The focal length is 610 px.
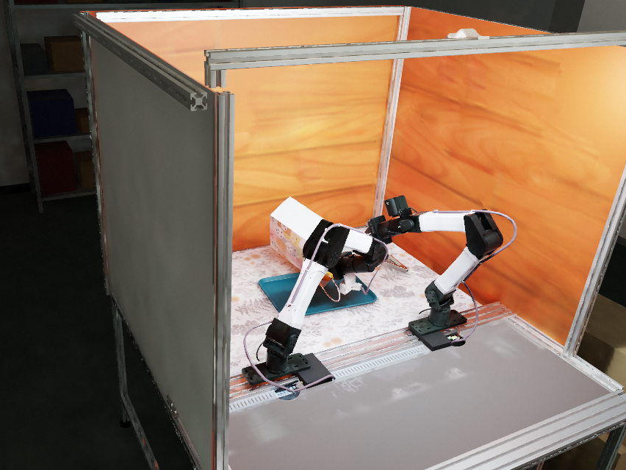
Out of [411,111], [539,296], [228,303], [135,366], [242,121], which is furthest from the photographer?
[135,366]

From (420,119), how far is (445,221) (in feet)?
2.27

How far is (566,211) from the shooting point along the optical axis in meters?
1.98

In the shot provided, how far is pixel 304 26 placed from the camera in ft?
7.42

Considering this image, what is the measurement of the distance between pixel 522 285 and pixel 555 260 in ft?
0.57

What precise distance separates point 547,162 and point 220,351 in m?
1.30

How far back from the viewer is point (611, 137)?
5.936 ft

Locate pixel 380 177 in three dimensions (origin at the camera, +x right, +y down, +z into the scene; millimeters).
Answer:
(296, -252, 2707)

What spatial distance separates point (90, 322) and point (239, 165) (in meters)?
1.46

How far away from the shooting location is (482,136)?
2.22 metres

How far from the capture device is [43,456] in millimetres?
2366

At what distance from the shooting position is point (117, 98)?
164.8cm

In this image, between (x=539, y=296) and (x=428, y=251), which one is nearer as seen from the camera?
(x=539, y=296)

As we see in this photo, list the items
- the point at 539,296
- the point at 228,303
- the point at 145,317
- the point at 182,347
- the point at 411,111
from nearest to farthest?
the point at 228,303, the point at 182,347, the point at 145,317, the point at 539,296, the point at 411,111

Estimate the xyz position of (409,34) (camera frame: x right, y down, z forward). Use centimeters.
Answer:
(37.7, -79.0, 244.3)

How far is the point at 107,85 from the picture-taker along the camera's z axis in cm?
173.5

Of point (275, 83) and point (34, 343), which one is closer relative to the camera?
point (275, 83)

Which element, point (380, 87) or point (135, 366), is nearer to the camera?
point (380, 87)

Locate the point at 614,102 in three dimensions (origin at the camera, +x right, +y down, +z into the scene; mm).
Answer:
(840, -370, 1785)

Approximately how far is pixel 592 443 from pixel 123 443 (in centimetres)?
179.2

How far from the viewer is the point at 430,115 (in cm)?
242.0

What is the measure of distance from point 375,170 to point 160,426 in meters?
1.47

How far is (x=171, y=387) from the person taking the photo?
163.2cm
